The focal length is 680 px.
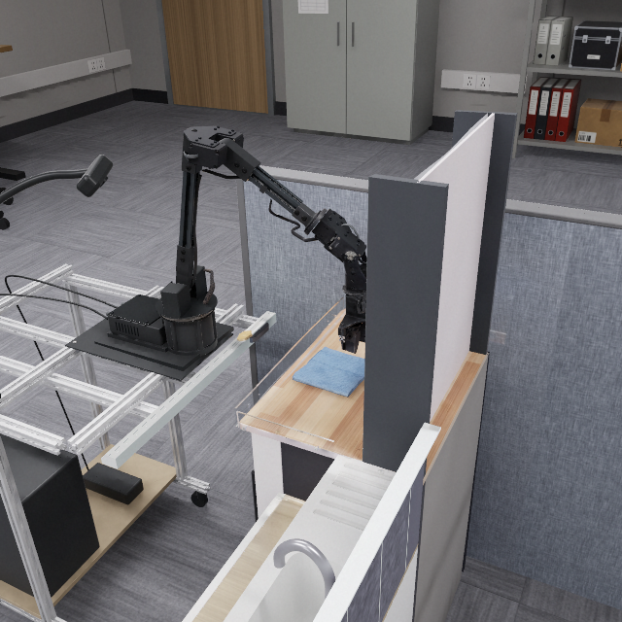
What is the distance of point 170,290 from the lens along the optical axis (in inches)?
43.94

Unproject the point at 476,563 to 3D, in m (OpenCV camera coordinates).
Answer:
(0.372, 0.566, 1.531)

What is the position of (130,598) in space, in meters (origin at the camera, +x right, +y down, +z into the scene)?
(-0.388, 0.619, 1.470)

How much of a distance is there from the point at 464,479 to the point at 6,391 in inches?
31.86

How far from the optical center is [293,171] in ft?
4.39

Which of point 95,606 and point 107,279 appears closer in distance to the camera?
point 95,606

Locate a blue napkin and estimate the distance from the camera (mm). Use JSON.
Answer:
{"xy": [351, 370], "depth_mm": 1133}

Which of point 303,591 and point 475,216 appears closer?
point 303,591

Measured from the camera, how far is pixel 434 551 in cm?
112.1

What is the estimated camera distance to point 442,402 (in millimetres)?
1065

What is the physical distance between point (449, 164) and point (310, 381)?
440 millimetres

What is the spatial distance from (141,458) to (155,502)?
0.12 m

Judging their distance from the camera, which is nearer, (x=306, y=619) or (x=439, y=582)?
(x=306, y=619)

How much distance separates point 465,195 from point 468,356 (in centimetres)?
34.8

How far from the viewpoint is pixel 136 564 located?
1.55 m

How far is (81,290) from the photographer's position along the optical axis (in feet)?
9.01

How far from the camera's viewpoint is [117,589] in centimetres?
149.0

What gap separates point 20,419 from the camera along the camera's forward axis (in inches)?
79.58
